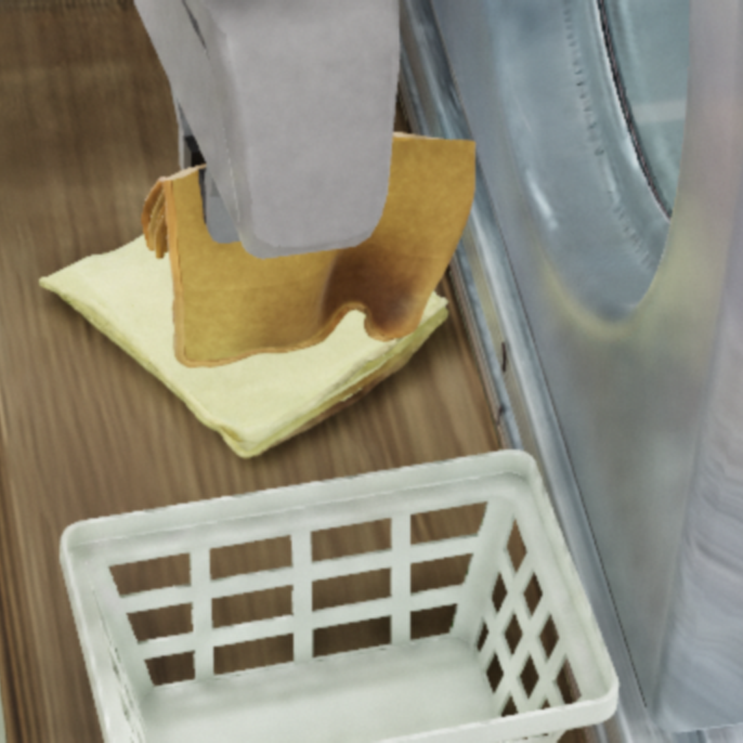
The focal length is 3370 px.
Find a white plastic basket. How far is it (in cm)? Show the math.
Position in the image: (398, 688)
Edges: (87, 669), (582, 587)
Span in pixels = √((582 - 87)² + (669 - 587)²) = 502 px
Physical span ≈ 15.0 cm
Distance from the camera = focal length × physical span / span in pixels = 3370 × 15.0 / 502 = 100.7 cm
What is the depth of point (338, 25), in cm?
86.2
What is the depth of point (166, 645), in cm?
103.0
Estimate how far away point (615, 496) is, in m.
1.01
